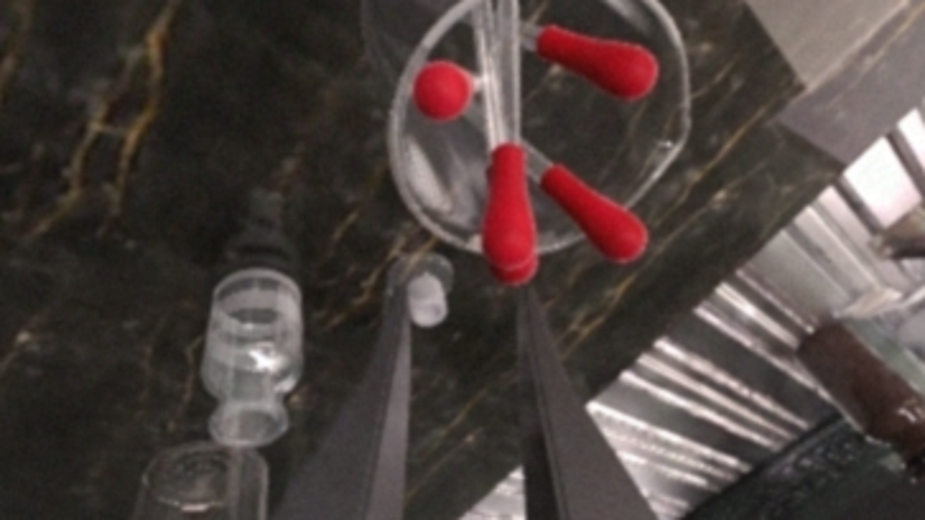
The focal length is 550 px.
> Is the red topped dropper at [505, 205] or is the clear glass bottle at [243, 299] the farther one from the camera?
the clear glass bottle
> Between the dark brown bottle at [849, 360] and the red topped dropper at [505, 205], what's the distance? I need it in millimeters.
426 mm
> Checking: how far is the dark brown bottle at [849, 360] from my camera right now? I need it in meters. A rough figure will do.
0.43 m
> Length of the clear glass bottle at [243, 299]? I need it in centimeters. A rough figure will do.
8 cm
